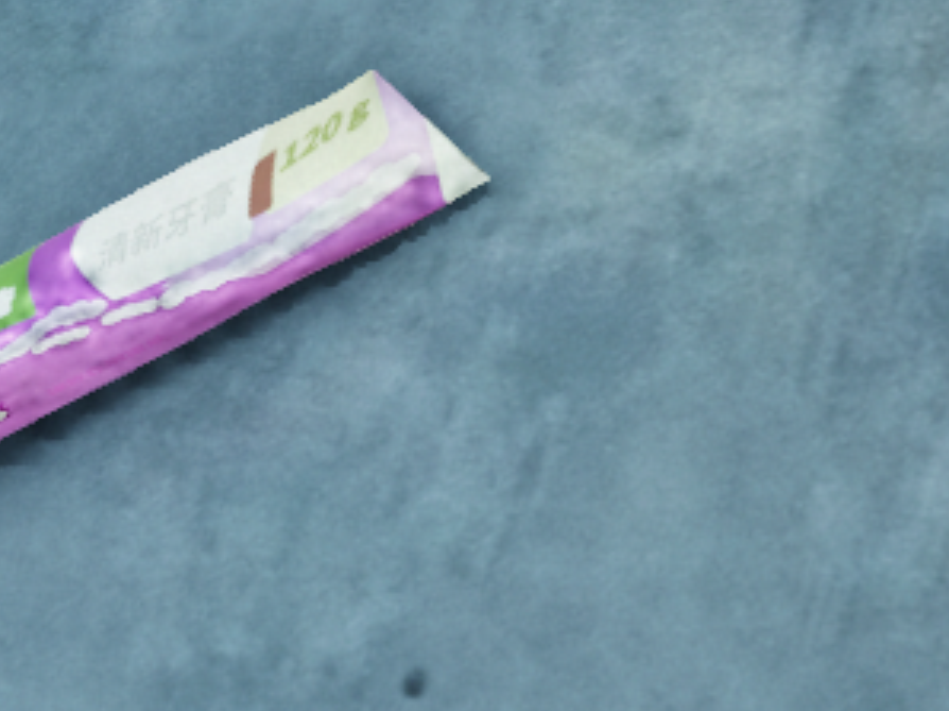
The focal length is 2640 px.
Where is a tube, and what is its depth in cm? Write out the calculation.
Position in the image: (383, 173)
Edges: (128, 194), (202, 334)
Span in pixels = sqrt((202 - 128)^2 + (334 - 194)^2) = 158 px
Actual span: about 3.5 cm
Distance = focal length * actual span / span in pixels = 2640 * 3.5 / 158 = 58.5 cm
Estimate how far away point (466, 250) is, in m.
0.555
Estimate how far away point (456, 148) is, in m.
0.563
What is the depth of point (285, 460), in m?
0.547
